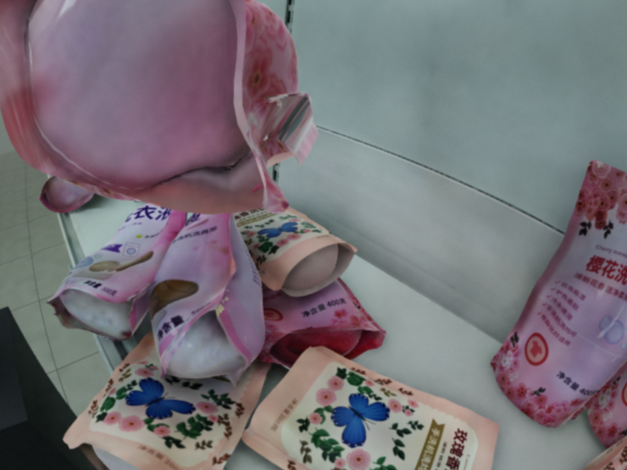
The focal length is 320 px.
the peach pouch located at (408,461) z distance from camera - 0.16m.
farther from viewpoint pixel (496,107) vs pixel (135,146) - Pixel (496,107).
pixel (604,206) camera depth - 0.15m.
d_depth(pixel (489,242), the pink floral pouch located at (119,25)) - 0.23m.
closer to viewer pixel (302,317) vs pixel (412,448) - Pixel (412,448).
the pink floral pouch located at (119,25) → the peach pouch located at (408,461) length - 0.24m.
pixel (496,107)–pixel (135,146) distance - 0.27m.
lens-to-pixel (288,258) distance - 0.26m.
